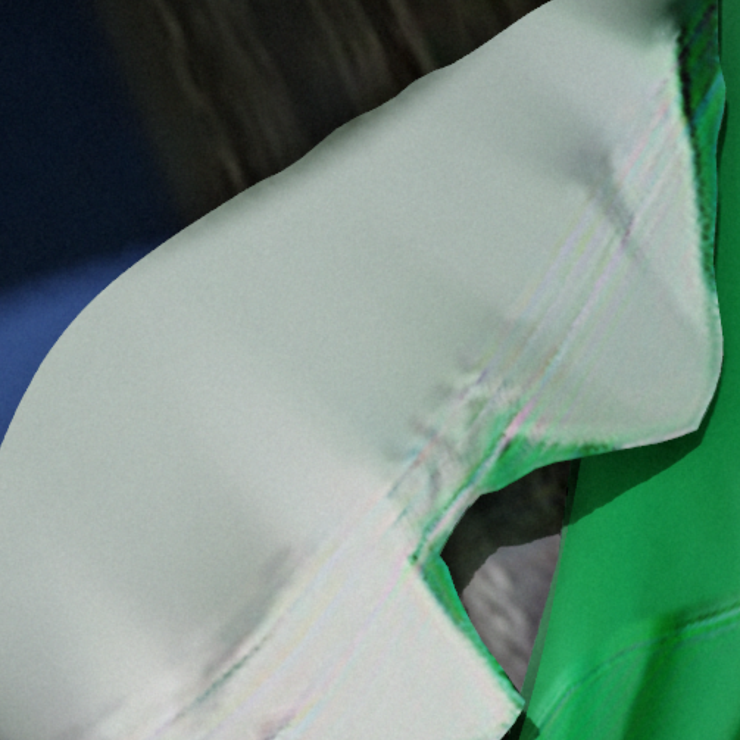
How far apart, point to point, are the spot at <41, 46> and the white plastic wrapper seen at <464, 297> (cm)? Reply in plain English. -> Straight-line distance, the spot at <41, 46> to the white plastic wrapper seen at <464, 297>: 11.1 cm.
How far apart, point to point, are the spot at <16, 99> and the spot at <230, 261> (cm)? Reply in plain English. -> Straight-line distance, the spot at <16, 99> to the spot at <230, 261>: 6.1 cm.
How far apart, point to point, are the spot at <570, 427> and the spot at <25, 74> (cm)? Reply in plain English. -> Straight-line distance, the spot at <570, 427> to the spot at <25, 74>: 14.0 cm.
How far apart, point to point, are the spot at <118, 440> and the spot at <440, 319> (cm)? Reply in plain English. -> Straight-line distance, the spot at <118, 440> to the spot at <440, 319>: 6.5 cm.
